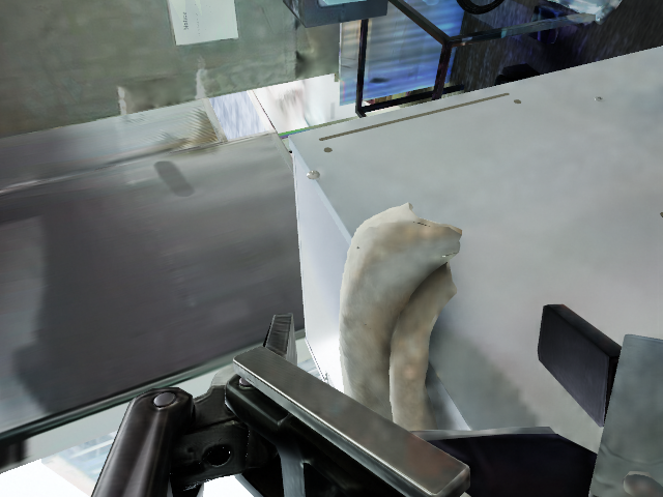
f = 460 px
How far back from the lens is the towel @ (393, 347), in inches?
~7.8in
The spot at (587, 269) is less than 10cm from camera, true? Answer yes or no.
no
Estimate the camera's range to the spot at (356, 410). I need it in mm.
~79mm
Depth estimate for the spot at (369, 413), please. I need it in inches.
~3.1in
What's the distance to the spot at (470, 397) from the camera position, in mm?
~184mm
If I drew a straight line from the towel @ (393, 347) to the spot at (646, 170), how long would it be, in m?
~0.205m
